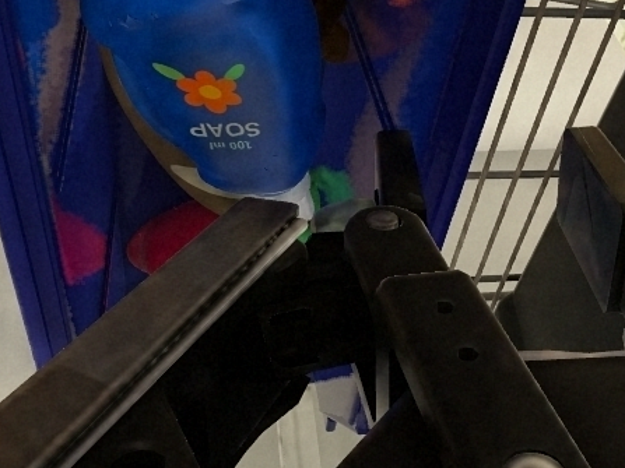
Operator: How far in front of the tool tip does the blue bottle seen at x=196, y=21 sit along the tool axis, ignoring sideways offset, in centimetres?
Robot: 8.8
Operator: so is the blue bottle left of the tool tip or what
True or false?
Robot: true
